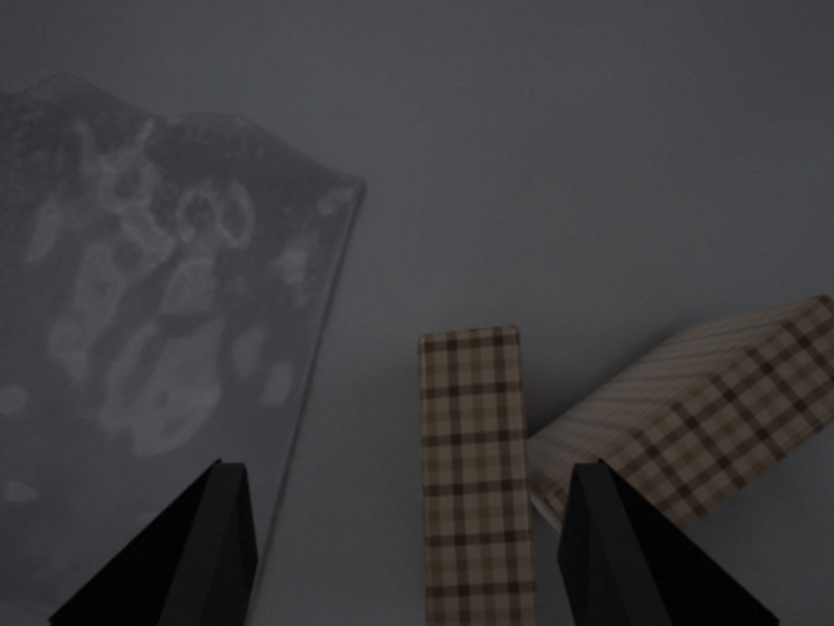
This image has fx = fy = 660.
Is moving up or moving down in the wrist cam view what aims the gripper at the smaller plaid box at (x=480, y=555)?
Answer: down
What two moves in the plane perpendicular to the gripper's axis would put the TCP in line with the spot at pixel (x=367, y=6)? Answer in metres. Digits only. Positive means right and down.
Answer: -0.016, -0.075
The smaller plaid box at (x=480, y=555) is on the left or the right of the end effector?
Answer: right
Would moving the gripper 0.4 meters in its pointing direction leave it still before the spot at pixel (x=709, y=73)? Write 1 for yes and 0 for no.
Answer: 0
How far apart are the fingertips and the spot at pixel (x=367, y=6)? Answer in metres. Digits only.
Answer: 0.260
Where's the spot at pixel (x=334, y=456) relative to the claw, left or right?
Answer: left
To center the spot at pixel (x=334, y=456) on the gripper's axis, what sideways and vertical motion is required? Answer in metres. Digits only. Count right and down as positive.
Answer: -0.029, 0.094
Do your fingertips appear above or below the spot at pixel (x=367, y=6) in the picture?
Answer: below
